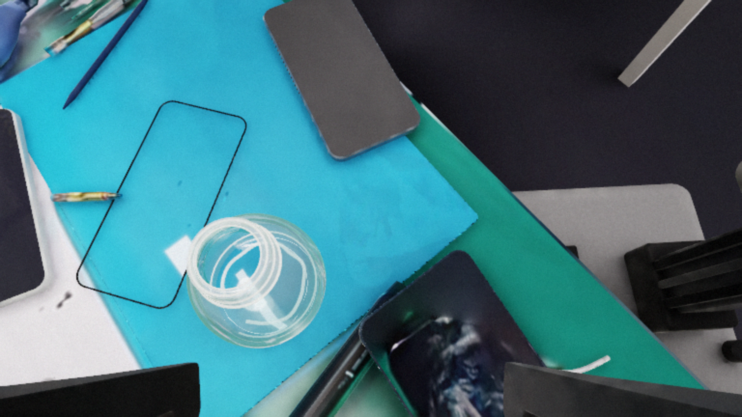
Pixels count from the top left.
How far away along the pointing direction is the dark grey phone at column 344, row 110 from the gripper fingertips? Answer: roughly 21.8 cm
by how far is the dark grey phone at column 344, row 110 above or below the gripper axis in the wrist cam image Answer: up: 9.8 cm
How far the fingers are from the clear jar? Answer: roughly 10.5 cm
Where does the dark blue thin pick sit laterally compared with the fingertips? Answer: left: 19.8 cm
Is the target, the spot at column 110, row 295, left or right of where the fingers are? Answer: left
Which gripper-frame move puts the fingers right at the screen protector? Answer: left: 15.1 cm, up: 3.0 cm, forward: 19.3 cm
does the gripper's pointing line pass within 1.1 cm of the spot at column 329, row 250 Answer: no
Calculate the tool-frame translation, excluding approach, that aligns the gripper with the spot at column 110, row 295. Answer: left: 16.7 cm, down: 2.8 cm
